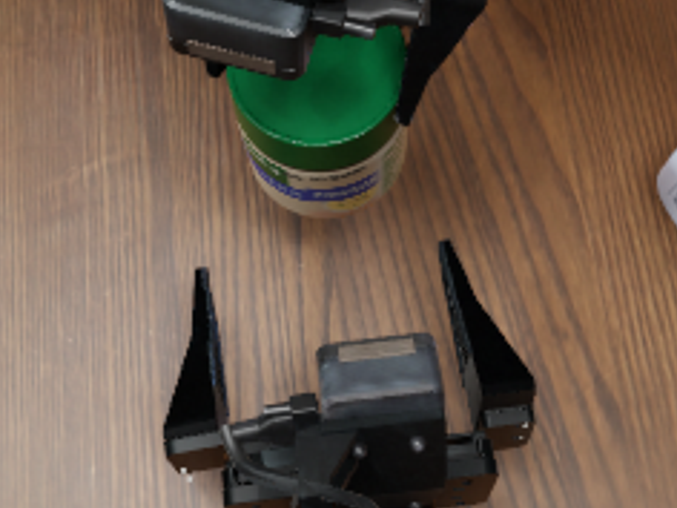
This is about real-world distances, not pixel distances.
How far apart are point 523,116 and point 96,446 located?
25.4 cm

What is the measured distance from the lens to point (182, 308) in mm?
620

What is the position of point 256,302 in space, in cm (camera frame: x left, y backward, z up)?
(3.8, -62.0, -2.2)

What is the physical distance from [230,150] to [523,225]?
0.144 m

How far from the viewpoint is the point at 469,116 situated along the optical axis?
2.123 ft

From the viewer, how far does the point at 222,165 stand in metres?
0.640

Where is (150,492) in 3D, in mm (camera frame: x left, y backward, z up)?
(83, -596, -104)

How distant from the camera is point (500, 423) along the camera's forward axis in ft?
1.713

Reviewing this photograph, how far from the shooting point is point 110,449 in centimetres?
60.1

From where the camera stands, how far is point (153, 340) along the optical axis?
0.615 metres

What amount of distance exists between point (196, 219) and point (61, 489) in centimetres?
13.7

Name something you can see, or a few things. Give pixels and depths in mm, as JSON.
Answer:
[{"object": "jar", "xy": [339, 193], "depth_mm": 523}]

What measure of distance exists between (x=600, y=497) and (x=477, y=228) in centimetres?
13.3

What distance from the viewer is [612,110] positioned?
0.648m

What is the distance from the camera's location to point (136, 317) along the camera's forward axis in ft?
2.030
